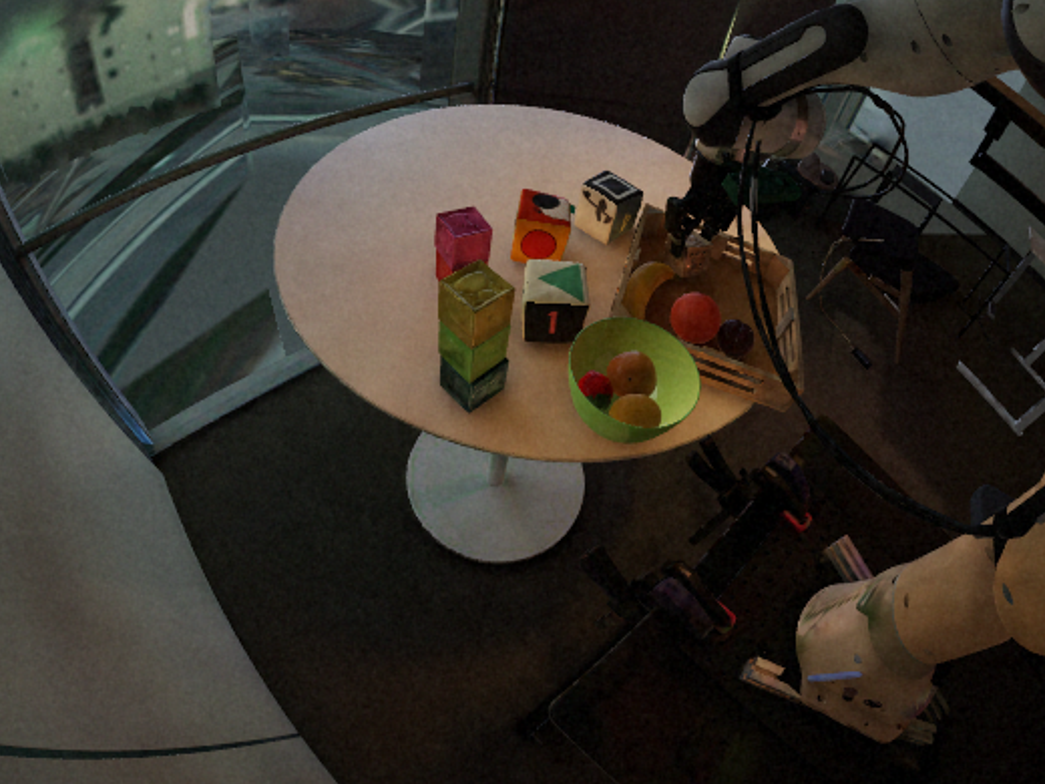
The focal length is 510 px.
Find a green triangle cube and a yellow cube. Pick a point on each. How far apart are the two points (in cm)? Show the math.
Green triangle cube: pixel (551, 290), depth ≈ 60.4 cm
Yellow cube: pixel (479, 296), depth ≈ 46.9 cm
Difference in the image plane ≈ 6.7 cm
Depth difference = 60.4 - 46.9 = 13.5 cm
Straight-line distance = √(difference in the image plane² + depth difference²) = √(6.7² + 13.5²) = 15.1 cm
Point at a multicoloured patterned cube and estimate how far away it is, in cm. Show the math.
Position in the image: (545, 226)
Opposite edges: (514, 224), (570, 232)
Apparent size = √((570 - 514)² + (232 - 224)²) = 57 px
Actual size ≈ 8.0 cm
Distance from the camera = focal length × actual size / apparent size = 510 × 8.0 / 57 = 71.6 cm
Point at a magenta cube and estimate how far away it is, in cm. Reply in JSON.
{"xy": [463, 234], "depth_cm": 61.0}
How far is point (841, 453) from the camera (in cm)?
30.6
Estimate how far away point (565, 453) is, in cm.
55.9
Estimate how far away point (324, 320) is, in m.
0.609
